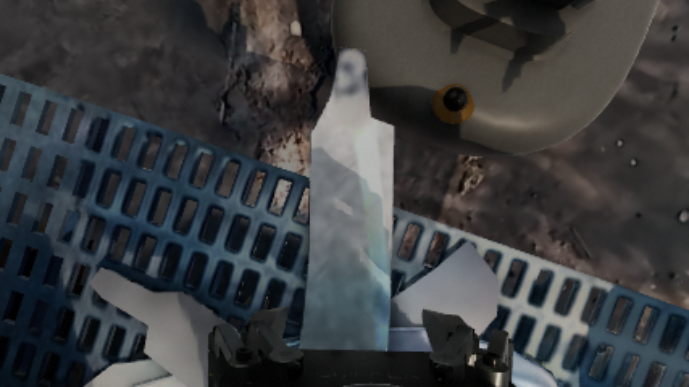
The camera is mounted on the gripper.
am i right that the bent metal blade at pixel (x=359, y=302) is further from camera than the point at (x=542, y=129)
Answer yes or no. No.
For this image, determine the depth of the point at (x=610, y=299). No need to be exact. About 26 centimeters.
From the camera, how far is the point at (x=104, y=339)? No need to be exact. About 26 centimeters.
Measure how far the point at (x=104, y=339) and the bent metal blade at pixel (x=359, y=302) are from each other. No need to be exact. About 19 centimeters.
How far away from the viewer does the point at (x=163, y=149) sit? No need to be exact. About 26 centimeters.
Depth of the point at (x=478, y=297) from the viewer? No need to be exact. About 25 centimeters.
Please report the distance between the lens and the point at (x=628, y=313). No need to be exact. About 26 centimeters.
